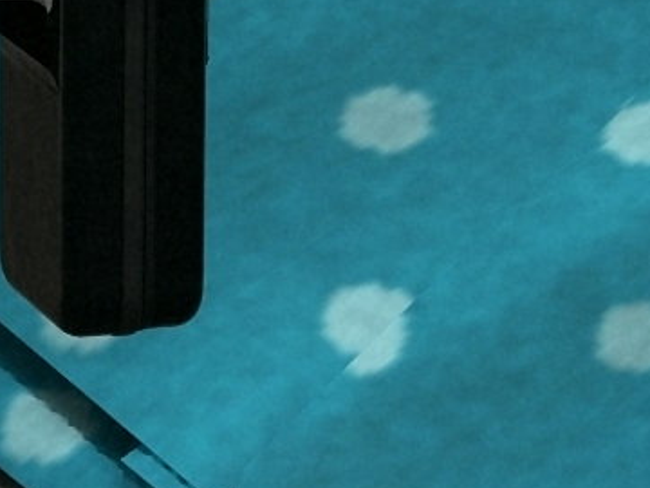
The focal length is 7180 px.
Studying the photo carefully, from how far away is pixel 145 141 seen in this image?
0.57m

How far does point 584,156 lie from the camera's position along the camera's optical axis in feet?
2.18

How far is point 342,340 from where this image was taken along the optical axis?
0.65 m

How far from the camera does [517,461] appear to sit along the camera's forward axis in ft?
2.10

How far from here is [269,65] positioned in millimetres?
673

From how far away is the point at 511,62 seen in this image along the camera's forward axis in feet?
2.21

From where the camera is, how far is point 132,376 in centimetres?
64.7

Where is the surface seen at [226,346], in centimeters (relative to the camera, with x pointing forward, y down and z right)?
(64.8, 0.9, -0.9)

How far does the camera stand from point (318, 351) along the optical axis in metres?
0.65

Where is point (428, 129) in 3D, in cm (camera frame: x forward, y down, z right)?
(66.7, -1.1, 1.0)

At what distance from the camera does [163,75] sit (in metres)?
0.57
